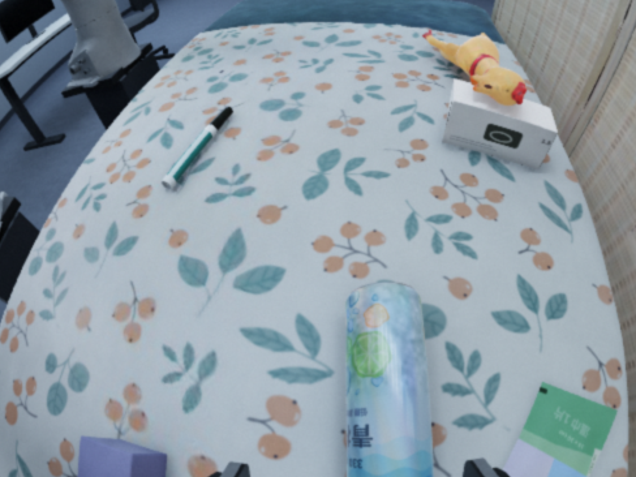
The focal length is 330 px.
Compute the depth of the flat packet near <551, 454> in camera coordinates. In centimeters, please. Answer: About 16.8 cm from the camera.
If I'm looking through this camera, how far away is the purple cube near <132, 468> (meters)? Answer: It's 0.158 m away.
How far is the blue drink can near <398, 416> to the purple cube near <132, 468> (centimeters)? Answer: ~18.2 cm
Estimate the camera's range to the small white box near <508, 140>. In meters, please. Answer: About 0.319 m.
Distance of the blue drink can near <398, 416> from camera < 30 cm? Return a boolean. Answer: true
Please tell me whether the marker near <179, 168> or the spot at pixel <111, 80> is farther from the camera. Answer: The spot at pixel <111, 80>, it's more distant.
